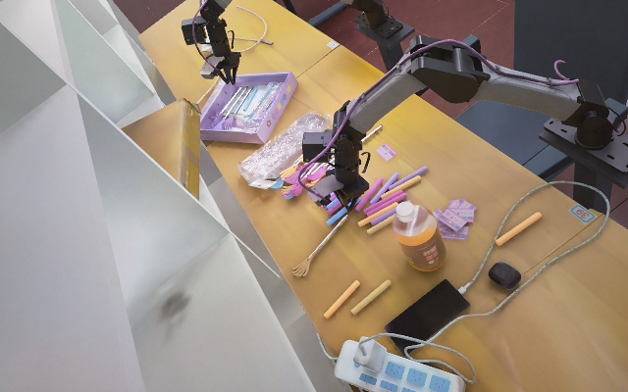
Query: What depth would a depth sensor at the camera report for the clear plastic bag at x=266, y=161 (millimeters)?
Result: 1308 mm
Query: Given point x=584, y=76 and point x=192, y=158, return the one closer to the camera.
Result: point x=192, y=158
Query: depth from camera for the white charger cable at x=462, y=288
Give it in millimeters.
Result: 892 mm
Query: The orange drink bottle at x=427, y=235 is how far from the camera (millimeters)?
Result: 837 mm
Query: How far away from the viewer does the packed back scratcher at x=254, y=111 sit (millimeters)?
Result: 1481 mm
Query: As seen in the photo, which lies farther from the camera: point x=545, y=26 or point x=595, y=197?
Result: point x=545, y=26
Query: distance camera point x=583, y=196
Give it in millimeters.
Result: 1063 mm
